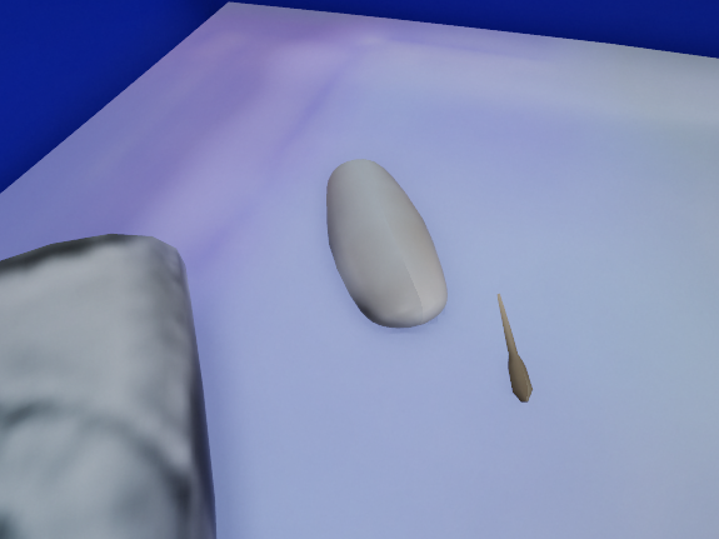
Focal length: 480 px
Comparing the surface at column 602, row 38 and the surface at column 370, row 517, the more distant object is the surface at column 602, row 38.
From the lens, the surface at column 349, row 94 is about 192 millimetres away.
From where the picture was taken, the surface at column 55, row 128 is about 187 millimetres away.
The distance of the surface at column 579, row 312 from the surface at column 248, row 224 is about 98 millimetres.
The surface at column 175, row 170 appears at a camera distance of 168 millimetres.
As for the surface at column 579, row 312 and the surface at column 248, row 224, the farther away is the surface at column 248, row 224.
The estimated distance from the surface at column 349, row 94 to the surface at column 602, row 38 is 116 millimetres.
